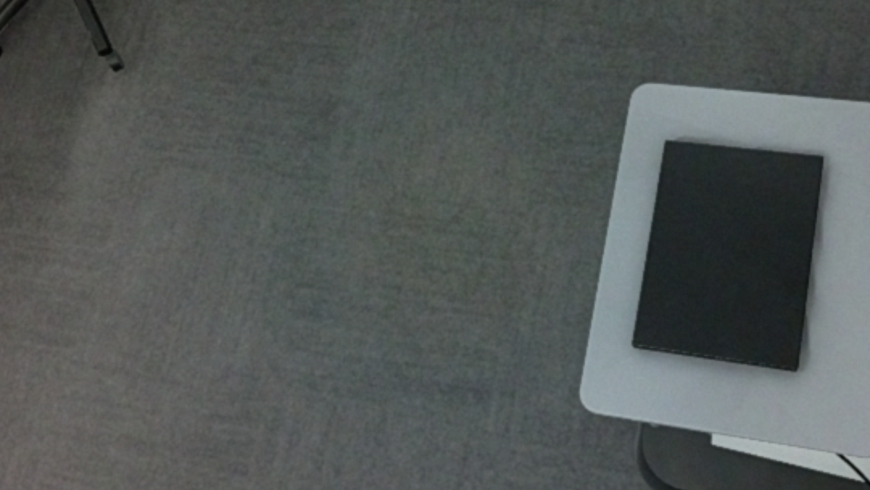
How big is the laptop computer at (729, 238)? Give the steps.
Physical size ≈ 32.1 cm
Edge pixels: (714, 361), (741, 148)
Size in pixels = √((741 − 714)² + (361 − 148)²) = 215 px
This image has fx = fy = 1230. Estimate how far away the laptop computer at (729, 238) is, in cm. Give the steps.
Depth = focal length × physical size ÷ size in pixels = 1230 × 32.1 ÷ 215 = 183.6 cm
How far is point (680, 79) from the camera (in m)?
2.769
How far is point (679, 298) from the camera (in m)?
1.753
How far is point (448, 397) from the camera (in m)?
2.642
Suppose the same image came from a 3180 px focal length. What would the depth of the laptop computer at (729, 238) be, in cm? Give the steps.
Depth = focal length × physical size ÷ size in pixels = 3180 × 32.1 ÷ 215 = 474.8 cm
